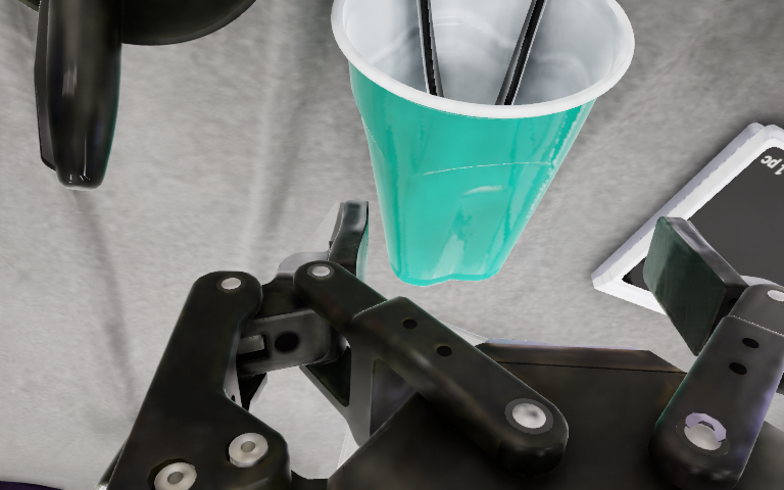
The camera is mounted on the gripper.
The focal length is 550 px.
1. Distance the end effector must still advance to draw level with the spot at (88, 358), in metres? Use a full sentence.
For the fingertips to be even with the spot at (88, 358), the arm must advance 0.154 metres.
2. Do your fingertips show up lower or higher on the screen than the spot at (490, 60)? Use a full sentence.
In the image, the fingertips appear lower than the spot at (490, 60).
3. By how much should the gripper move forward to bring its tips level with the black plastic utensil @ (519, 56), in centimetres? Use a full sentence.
Along the gripper's pointing direction, the black plastic utensil @ (519, 56) lies ahead of the fingertips by 6.4 centimetres.
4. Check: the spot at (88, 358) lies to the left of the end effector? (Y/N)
Y
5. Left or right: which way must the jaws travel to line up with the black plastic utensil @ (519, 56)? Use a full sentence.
Measured against the claw, the black plastic utensil @ (519, 56) lies right.
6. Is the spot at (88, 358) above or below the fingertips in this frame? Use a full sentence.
The spot at (88, 358) appears below the fingertips in the frame.
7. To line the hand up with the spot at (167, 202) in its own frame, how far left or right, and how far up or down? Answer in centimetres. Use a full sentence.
In the tool frame, pointing the fingers straight at the spot at (167, 202) calls for a shift of 16.3 centimetres left and 4.9 centimetres down.
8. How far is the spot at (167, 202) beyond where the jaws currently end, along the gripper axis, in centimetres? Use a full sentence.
The forward distance from the fingertips along the tool axis to the spot at (167, 202) is 11.4 centimetres.
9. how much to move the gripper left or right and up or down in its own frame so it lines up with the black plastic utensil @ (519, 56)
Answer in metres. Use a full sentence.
In the gripper's own frame, pointing the fingers straight at the black plastic utensil @ (519, 56) calls for a shift of 0.012 metres right and 0.039 metres up.
